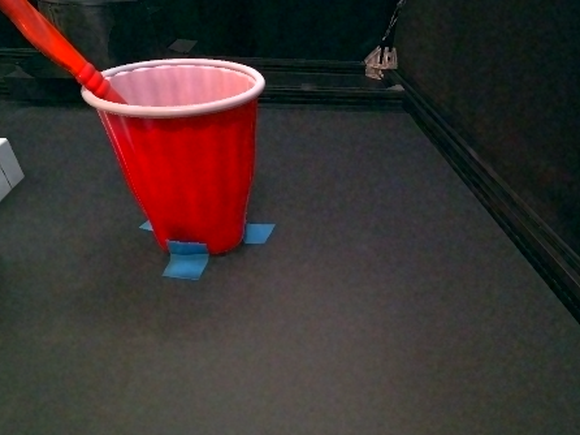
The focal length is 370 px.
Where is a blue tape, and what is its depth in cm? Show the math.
Location: (195, 261)
Endpoints: (170, 258), (207, 262)
Size in pixels = √((207 - 170)² + (262 - 258)²) = 37 px
True size ≈ 2.6 cm
Distance = focal length × true size / size in pixels = 370 × 2.6 / 37 = 26.0 cm
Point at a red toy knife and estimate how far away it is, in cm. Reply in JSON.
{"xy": [68, 61], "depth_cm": 18.4}
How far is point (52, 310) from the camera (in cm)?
21.6
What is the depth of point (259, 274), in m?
0.249
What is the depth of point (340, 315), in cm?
22.4
